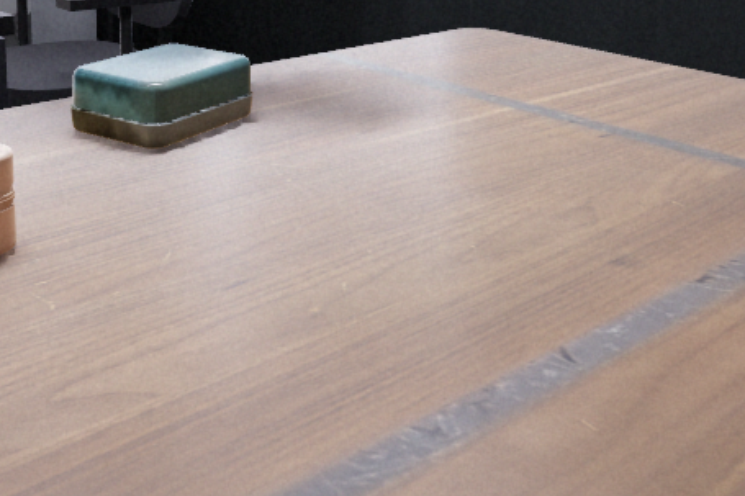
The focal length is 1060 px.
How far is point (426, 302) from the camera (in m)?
0.467
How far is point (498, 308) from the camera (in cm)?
46.1
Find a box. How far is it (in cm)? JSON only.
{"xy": [243, 105], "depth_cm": 73.5}
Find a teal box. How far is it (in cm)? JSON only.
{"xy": [121, 92], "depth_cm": 67.5}
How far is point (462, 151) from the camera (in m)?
0.677
